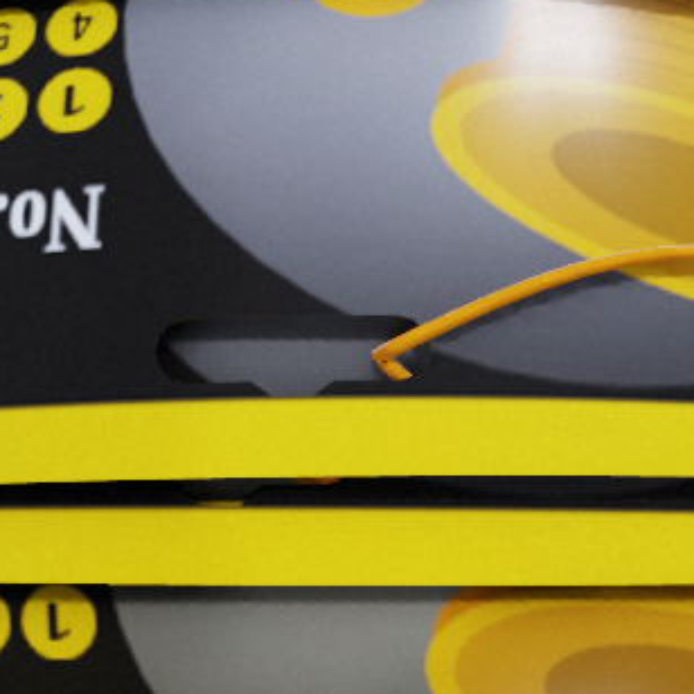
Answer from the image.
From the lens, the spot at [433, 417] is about 8 cm away.
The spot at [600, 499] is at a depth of 9 cm.
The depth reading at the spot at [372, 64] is 9 cm.
